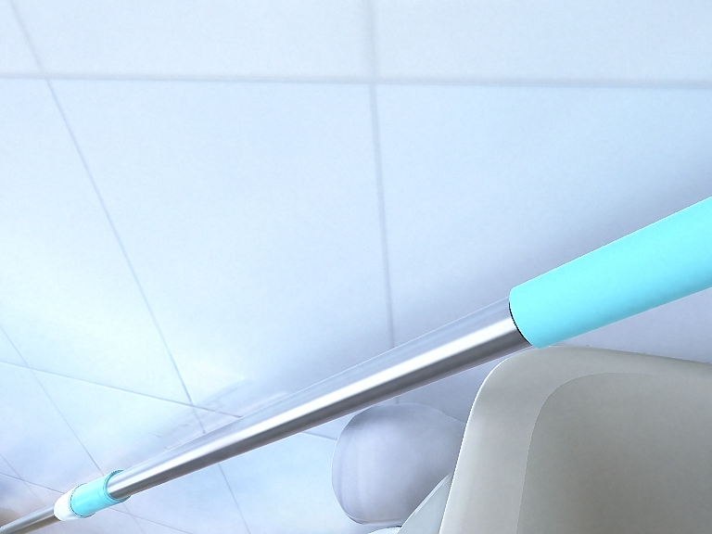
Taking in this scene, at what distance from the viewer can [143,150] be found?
0.319 m

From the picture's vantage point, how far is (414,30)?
0.747 feet

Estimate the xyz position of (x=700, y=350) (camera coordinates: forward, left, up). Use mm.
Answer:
(280, -182, -44)

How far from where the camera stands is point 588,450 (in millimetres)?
278

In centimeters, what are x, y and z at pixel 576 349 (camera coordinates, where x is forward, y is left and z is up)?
(29.8, -12.4, -4.7)

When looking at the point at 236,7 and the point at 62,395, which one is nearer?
the point at 236,7

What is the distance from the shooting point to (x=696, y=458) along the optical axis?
0.281 m

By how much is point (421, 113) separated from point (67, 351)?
426 millimetres

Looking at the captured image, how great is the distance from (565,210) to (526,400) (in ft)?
0.324

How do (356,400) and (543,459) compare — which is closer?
(543,459)

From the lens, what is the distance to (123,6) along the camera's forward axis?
0.265m

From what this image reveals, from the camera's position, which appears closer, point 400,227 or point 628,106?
point 628,106

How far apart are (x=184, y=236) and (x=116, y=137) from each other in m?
0.074

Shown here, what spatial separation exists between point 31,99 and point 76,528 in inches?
31.36

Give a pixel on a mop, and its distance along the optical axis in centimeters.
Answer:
[618,276], 18.7 centimeters

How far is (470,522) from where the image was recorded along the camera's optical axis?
0.228 meters

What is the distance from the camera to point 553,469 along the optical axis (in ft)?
0.836

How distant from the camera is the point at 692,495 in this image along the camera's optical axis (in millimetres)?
287
